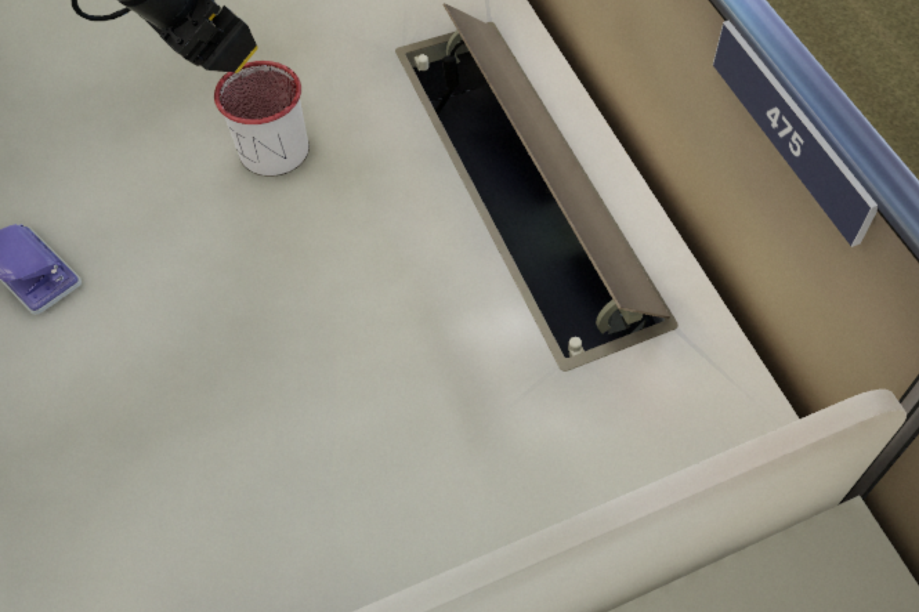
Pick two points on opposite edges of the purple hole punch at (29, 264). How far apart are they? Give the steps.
True span ≈ 5.7 cm
Edges: (8, 286), (47, 247)
Apparent span = sqrt((47 - 8)^2 + (286 - 247)^2) = 55 px
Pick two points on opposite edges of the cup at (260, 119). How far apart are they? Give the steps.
True span ≈ 8.4 cm
Edges: (230, 133), (301, 102)
Apparent span = sqrt((301 - 230)^2 + (133 - 102)^2) = 77 px
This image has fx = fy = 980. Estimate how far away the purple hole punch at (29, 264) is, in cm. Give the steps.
Distance from the camera = focal length * true span / apparent span = 980 * 5.7 / 55 = 101.6 cm
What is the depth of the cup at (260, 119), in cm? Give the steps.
Distance from the camera = focal length * true span / apparent span = 980 * 8.4 / 77 = 106.9 cm
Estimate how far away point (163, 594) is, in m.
0.848
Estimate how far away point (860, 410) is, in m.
0.720
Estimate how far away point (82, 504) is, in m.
0.891
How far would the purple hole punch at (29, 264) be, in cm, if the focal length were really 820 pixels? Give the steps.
Distance from the camera = focal length * true span / apparent span = 820 * 5.7 / 55 = 85.0 cm
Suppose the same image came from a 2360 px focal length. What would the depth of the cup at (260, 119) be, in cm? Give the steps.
Distance from the camera = focal length * true span / apparent span = 2360 * 8.4 / 77 = 257.5 cm
